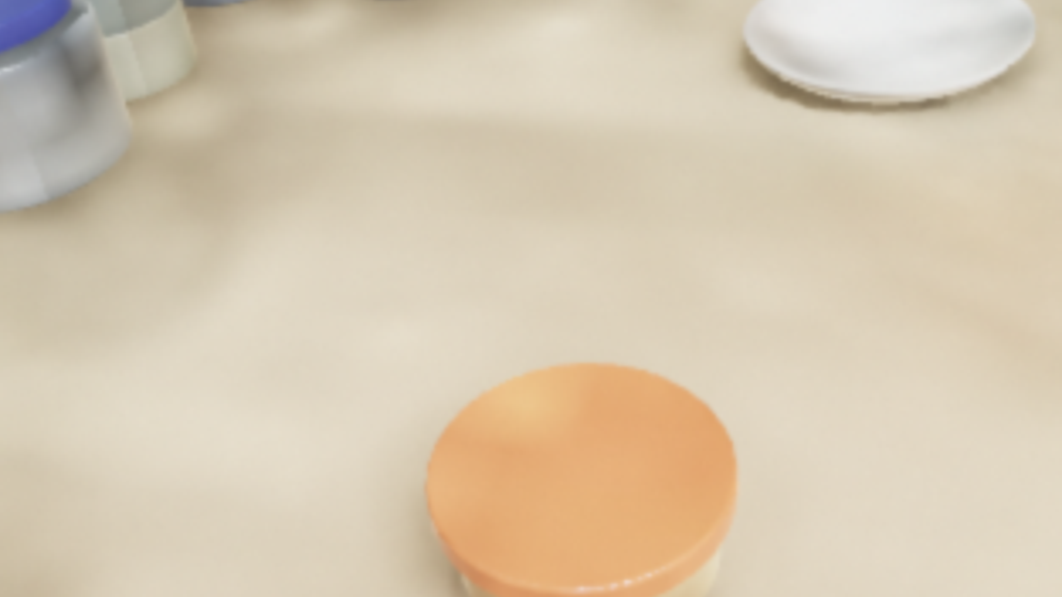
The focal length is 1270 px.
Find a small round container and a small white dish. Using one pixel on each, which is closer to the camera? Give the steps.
Small round container: pixel (609, 503), depth ≈ 30.1 cm
Small white dish: pixel (873, 28), depth ≈ 53.2 cm
Compare the depths: 30.1 < 53.2
Closer to the camera: small round container
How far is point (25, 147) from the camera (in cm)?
49.8
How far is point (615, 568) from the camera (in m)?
0.285
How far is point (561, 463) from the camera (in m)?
0.314
